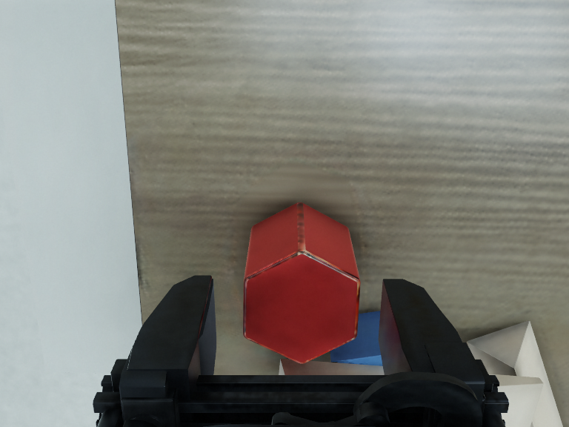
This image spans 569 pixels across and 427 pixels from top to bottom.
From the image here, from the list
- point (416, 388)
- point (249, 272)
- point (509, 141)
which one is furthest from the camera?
point (509, 141)

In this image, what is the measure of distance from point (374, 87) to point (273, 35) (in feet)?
0.126

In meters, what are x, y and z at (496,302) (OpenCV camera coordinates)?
(0.084, 0.035, 0.231)

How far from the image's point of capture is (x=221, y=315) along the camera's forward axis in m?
0.234

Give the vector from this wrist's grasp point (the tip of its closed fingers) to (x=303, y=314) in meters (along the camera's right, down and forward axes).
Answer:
(0.002, 0.002, 0.000)

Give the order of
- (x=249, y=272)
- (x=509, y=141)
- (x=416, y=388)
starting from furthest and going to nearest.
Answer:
(x=509, y=141), (x=249, y=272), (x=416, y=388)

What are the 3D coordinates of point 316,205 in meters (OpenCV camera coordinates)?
(0.012, -0.003, 0.216)

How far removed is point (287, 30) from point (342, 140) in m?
0.042

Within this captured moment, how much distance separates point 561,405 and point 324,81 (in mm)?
174

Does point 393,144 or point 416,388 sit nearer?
point 416,388

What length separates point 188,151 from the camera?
0.208 meters

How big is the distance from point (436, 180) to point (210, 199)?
8.2 cm

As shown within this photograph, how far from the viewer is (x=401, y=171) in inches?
8.27

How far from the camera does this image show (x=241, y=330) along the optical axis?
0.778 feet

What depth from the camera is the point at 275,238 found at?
0.196 m

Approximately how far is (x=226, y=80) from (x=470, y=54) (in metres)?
0.082

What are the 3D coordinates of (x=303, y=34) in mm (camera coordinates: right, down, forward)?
(6, -59, 192)

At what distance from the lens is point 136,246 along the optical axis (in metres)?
0.223

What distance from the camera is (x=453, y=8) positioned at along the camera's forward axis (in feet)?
0.618

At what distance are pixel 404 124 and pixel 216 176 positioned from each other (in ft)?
0.227

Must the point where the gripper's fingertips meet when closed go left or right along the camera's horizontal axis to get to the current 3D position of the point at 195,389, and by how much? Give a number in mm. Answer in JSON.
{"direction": "left", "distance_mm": 26}

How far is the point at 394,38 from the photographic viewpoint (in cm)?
19.2

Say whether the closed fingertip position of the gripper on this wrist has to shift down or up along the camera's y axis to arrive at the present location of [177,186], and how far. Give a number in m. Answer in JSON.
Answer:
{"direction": "up", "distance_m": 0.041}

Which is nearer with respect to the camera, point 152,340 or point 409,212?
point 152,340

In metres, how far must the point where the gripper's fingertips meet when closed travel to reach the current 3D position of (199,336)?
0.044

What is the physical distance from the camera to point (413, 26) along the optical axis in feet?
0.626
